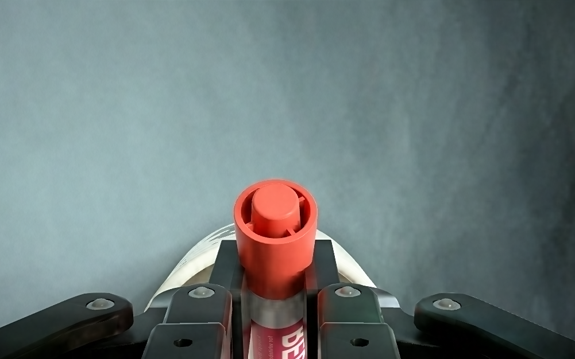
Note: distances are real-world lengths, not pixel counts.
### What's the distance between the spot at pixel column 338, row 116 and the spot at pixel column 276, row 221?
7.1 inches.

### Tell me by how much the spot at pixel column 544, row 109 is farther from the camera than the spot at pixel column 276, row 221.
7.0 inches.

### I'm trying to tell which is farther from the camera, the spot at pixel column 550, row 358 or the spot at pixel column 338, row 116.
The spot at pixel column 338, row 116.

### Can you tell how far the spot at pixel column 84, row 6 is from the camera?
12.3 inches.

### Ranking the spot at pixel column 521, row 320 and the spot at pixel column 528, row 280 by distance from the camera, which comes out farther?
The spot at pixel column 528, row 280.

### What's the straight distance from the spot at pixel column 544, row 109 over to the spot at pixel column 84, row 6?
8.6 inches.

